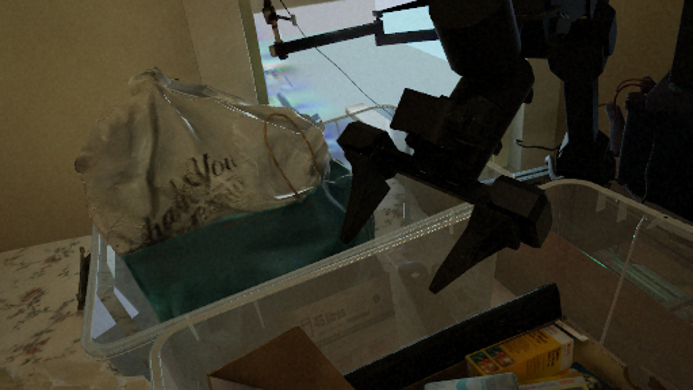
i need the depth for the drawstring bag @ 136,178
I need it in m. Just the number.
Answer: 0.61
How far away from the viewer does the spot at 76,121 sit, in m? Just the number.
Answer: 1.31
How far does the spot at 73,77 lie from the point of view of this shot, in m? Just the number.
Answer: 1.26
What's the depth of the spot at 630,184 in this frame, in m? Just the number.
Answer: 1.11
